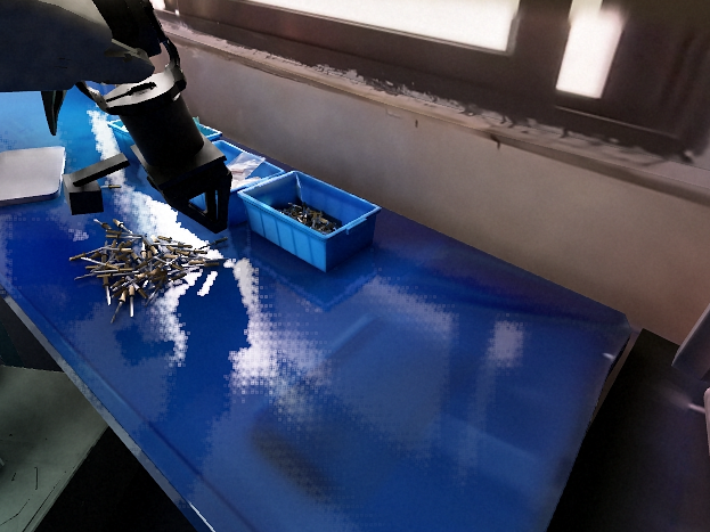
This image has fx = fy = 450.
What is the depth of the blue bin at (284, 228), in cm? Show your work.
Physical size ≈ 16.5 cm
Opposite edges: (242, 190), (367, 246)
Apparent size = sqrt((367 - 242)^2 + (246 - 190)^2) = 137 px
Distance = focal length * physical size / apparent size = 450 * 16.5 / 137 = 54.2 cm
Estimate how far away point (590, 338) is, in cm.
45.6
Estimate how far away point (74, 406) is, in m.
0.885
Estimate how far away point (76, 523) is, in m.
0.800
